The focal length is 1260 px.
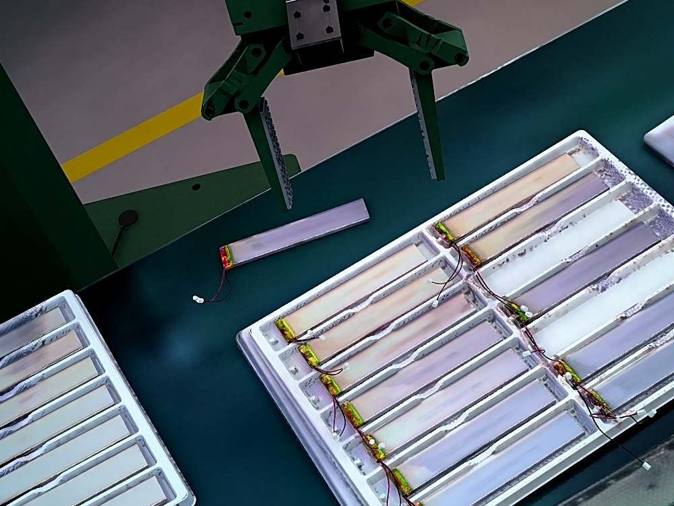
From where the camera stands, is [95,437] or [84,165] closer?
[95,437]

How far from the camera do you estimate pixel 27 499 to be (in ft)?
2.989

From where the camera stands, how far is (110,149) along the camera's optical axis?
232.9cm

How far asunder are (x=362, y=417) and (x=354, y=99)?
1.425 meters

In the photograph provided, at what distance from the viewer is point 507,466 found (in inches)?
33.01

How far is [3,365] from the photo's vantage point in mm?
1005

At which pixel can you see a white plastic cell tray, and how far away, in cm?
(74, 314), 102.2 cm

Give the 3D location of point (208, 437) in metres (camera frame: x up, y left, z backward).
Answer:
(-0.137, 0.095, -0.932)

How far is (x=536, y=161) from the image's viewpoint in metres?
1.010

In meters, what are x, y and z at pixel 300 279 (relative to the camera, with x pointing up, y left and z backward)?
(-0.021, 0.029, -1.011)

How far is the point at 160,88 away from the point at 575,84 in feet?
4.756

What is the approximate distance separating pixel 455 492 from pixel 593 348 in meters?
0.146

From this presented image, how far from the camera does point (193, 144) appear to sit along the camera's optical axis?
7.495 feet

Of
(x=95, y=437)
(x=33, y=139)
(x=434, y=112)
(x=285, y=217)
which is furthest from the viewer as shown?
(x=33, y=139)

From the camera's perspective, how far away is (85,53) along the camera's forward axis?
253.9 cm

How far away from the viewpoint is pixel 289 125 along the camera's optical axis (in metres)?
2.256

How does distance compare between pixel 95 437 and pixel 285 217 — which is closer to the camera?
pixel 95 437

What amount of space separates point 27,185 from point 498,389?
562 mm
